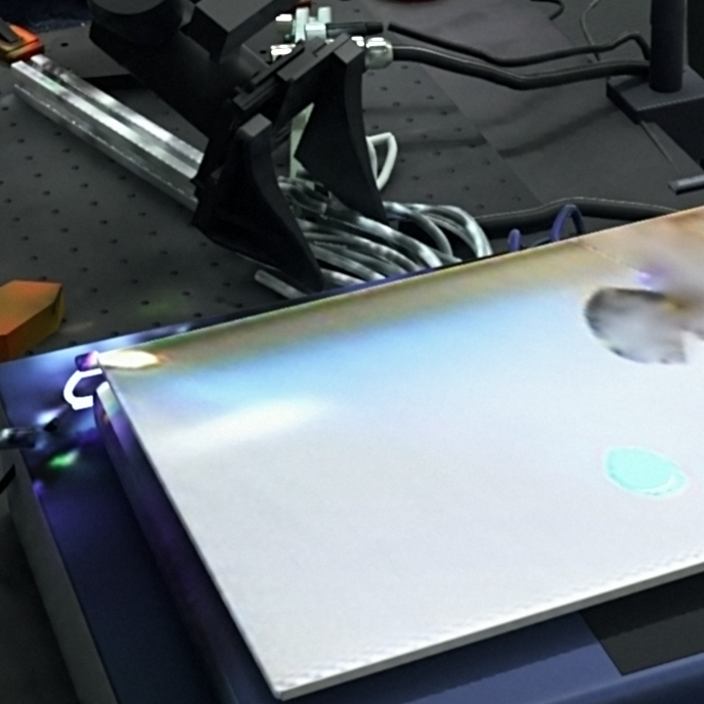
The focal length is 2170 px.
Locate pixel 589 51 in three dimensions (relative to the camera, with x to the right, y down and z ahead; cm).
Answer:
(17.3, -21.8, 156.9)

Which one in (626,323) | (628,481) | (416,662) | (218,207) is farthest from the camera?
(218,207)

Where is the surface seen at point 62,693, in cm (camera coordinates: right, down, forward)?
(-13.8, 16.3, 105.4)

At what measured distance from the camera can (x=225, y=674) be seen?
0.88 meters

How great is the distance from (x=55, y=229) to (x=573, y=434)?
1.690 ft

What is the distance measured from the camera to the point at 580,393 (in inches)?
39.36

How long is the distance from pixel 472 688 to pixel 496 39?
2.748 ft

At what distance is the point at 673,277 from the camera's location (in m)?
1.08

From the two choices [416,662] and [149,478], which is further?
[149,478]

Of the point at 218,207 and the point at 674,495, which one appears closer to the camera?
the point at 674,495

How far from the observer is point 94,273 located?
1341 millimetres

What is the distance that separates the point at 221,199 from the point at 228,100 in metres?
0.06

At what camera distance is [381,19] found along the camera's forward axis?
5.322 feet

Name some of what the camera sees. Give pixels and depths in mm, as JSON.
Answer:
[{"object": "coiled grey cable", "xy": [318, 236], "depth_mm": 1307}, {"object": "black cable", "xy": [416, 52], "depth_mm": 1430}, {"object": "laptop", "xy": [401, 613], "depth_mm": 879}]

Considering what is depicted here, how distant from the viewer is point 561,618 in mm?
899

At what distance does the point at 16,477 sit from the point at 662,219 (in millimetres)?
355

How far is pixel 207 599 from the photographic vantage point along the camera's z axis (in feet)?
3.01

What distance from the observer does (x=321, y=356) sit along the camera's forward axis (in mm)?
1032
